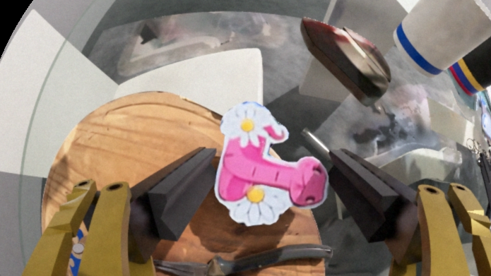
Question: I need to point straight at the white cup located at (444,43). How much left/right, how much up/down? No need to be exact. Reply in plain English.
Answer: The offset is 22cm to the right and 14cm up.

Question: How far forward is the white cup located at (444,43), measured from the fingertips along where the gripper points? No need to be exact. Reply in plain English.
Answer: Approximately 6cm.

